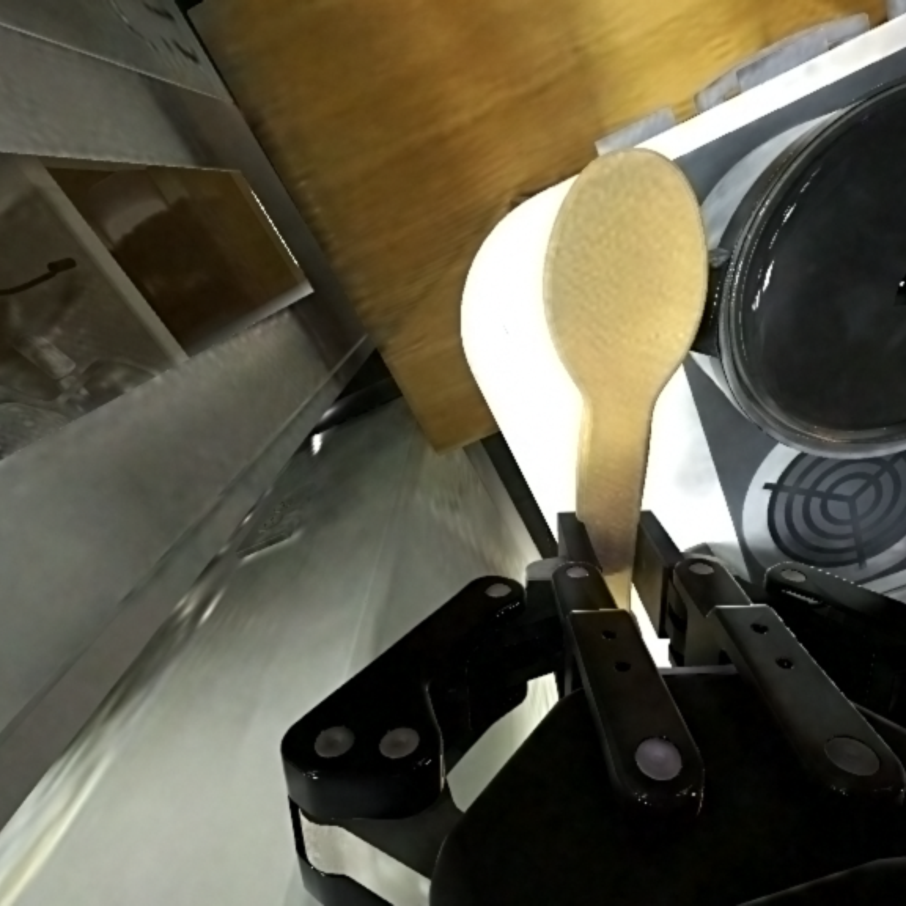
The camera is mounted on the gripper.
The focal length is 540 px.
Input: Please report the distance between the fingertips and the lid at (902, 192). I need it in cm. No need to be exact.
Output: 13
